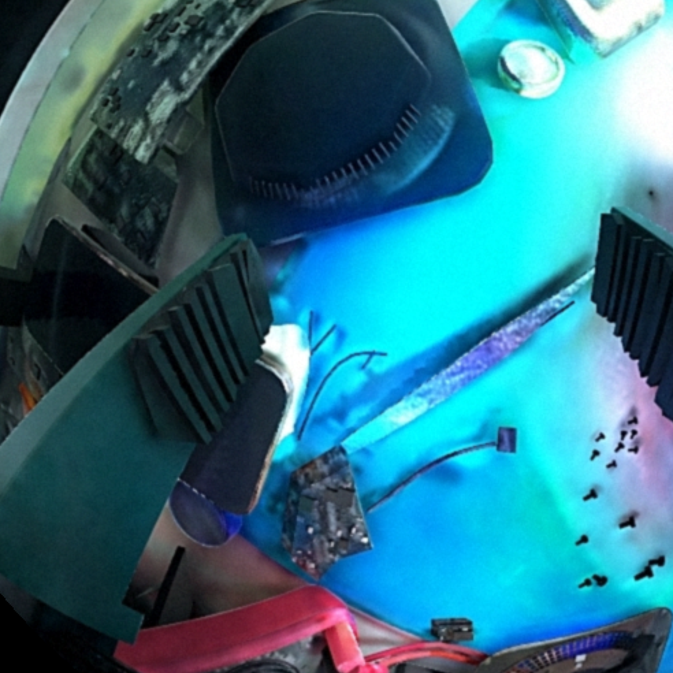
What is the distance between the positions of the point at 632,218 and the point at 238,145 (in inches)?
5.81

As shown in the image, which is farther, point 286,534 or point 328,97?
point 286,534

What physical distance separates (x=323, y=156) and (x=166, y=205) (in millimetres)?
82

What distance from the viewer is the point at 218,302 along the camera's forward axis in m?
0.068

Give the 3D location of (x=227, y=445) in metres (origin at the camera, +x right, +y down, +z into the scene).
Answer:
(-0.045, 0.045, 0.141)

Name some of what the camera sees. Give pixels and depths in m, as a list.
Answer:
- long thin strip [495,346]: 0.124 m
- dark rounded square block [285,110]: 0.132 m
- circuit board [204,2]: 0.149 m

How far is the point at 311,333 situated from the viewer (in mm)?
151

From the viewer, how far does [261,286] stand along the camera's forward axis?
0.289 ft

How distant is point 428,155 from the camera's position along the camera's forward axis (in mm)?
129

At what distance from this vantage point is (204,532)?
0.518 feet

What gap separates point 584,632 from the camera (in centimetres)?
11.3

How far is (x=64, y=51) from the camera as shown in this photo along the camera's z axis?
0.088 m

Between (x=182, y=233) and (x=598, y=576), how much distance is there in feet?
0.876

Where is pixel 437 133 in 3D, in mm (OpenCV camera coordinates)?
(39, -83, 128)

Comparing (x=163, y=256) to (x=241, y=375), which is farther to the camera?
(x=163, y=256)

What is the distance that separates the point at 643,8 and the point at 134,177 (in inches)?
11.58

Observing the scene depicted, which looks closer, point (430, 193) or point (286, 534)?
point (430, 193)

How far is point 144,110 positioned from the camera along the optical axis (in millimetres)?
156
